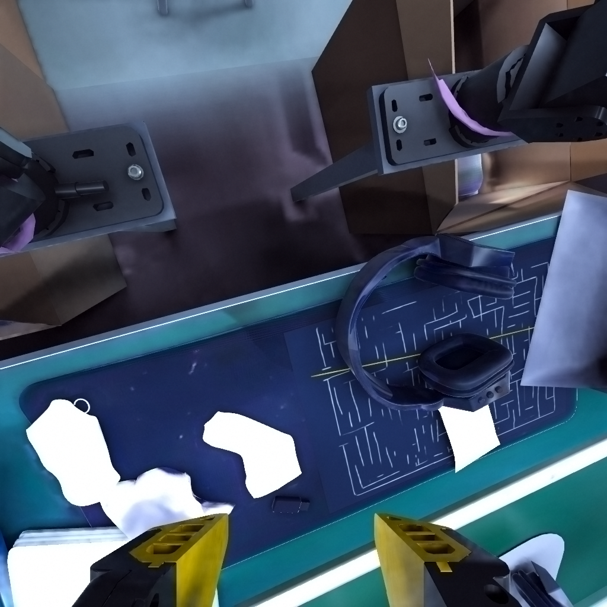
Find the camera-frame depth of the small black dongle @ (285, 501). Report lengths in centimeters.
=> about 38.3 cm
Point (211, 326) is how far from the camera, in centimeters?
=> about 32.5 cm
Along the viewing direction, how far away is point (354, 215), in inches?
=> about 40.6 in
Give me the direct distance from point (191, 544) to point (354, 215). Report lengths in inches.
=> about 40.0 in
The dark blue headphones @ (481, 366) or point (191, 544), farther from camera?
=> the dark blue headphones @ (481, 366)
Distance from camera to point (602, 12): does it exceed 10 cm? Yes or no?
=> yes
